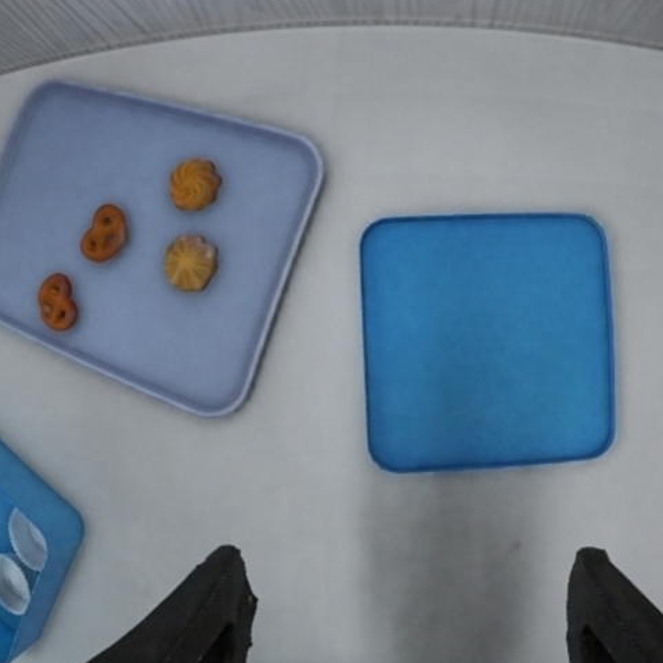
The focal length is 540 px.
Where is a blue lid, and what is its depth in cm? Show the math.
Location: (471, 302)
Edges: (482, 213), (494, 469)
Apparent size = √((494 - 482)² + (469 - 213)²) = 256 px
Physical size ≈ 19.0 cm
Depth = focal length × physical size / apparent size = 540 × 19.0 / 256 = 40.1 cm
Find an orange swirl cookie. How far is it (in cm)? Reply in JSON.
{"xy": [198, 187], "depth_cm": 37.8}
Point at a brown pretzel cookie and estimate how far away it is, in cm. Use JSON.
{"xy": [98, 253], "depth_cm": 38.0}
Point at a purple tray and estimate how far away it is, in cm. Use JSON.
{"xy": [62, 187], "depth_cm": 39.4}
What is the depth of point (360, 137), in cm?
39.5
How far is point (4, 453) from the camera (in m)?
0.38
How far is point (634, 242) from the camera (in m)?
0.39
